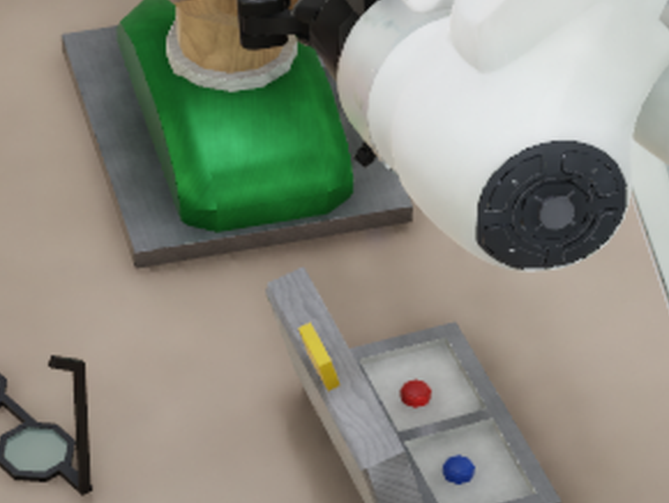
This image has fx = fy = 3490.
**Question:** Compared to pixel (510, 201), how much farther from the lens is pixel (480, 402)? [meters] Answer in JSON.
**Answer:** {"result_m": 0.32}

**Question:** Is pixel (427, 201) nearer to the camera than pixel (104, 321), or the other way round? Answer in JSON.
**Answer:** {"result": "pixel (427, 201)"}

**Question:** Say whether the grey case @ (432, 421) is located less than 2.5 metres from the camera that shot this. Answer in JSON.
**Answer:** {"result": true}

